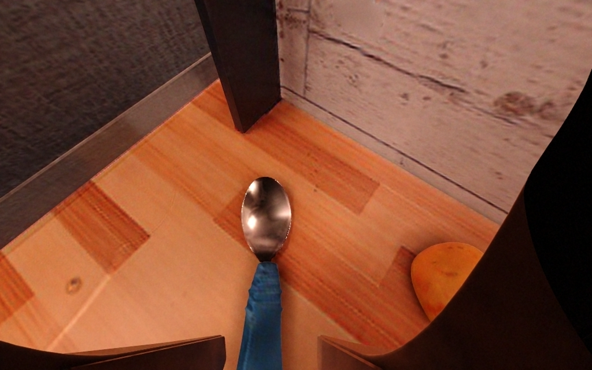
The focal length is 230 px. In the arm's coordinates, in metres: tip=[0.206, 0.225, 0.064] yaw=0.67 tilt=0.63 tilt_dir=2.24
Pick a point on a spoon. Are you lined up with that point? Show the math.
Spoon: pixel (258, 219)
Going straight down, the gripper lands at: (274, 338)
Offset right in the picture ~ -0.015 m
Offset up in the picture ~ 0.062 m
Picture right, in the arm's axes = (cos(yaw), sin(yaw)) = (cos(0.67), sin(0.67)) = (0.784, 0.621)
Picture up, in the arm's axes = (-sin(yaw), cos(yaw)) = (-0.621, 0.784)
Move = offset right * picture right + offset up * picture up = -0.015 * (0.784, 0.621) + 0.062 * (-0.621, 0.784) = (-0.050, 0.039) m
Target = tip + move = (0.206, 0.225) + (-0.050, 0.039) = (0.156, 0.264) m
Length of the move = sqrt((-0.050)**2 + 0.039**2) = 0.063 m
Lined up (within 0.02 m)? 0.063 >= 0.02, so no
